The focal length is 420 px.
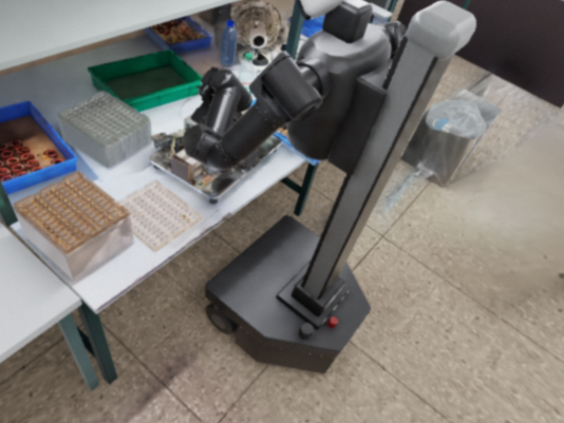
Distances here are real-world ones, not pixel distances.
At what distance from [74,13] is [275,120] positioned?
0.632 meters

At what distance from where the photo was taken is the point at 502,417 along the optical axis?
6.145ft

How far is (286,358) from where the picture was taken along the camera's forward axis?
5.751ft

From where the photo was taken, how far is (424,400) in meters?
1.862

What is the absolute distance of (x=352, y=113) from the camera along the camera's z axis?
3.519ft

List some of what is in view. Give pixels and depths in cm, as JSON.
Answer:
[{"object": "pocket tray", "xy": [167, 211], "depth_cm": 136.9}, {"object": "desk fan", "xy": [258, 24], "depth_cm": 198.6}, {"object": "blue crate", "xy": [16, 185], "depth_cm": 131.9}]

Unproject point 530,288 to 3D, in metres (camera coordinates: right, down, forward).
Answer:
(1.479, 0.458, 2.422)

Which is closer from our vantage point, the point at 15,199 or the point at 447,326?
the point at 15,199

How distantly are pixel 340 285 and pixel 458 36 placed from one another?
1.101 meters

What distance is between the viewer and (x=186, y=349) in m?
1.830

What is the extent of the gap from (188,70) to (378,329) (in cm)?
151.5

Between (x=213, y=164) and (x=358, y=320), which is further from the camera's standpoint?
(x=358, y=320)

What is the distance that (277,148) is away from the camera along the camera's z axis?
1689 millimetres

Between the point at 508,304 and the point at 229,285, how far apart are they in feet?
5.309

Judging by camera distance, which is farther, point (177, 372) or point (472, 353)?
point (472, 353)

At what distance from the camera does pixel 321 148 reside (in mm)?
1175

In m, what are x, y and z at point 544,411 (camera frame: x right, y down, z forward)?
(1.246, 0.952, 1.925)

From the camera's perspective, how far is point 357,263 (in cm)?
231.4
